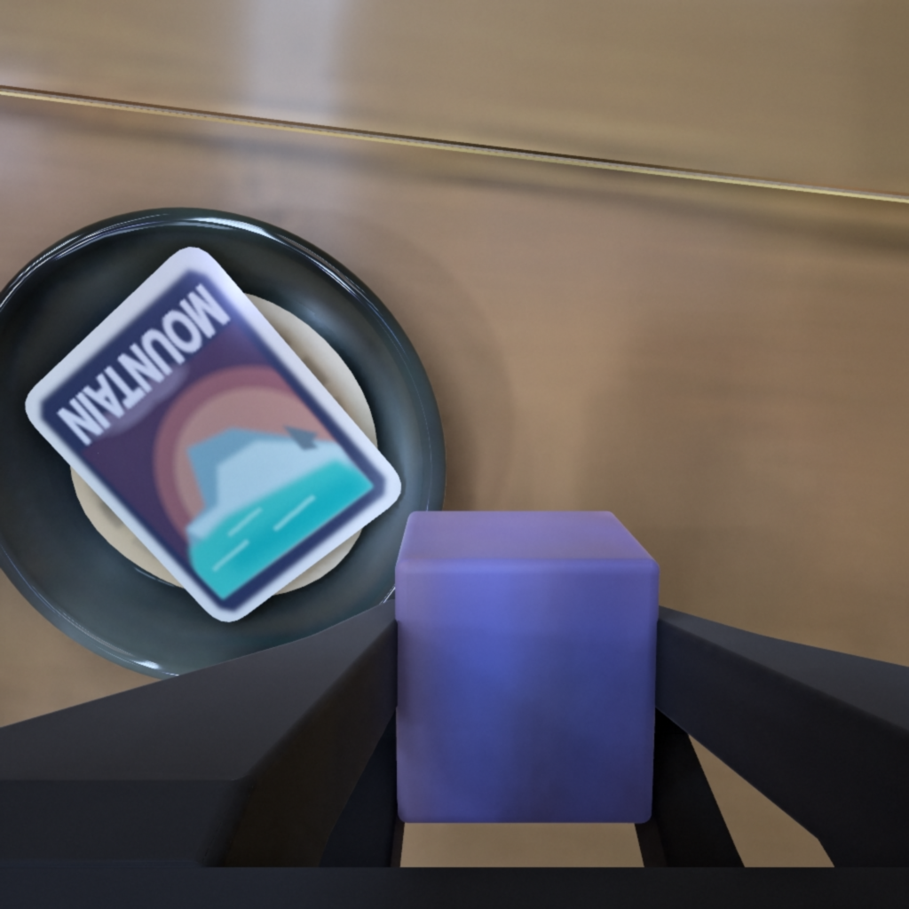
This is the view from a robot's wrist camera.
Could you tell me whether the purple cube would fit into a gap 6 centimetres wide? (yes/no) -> Yes
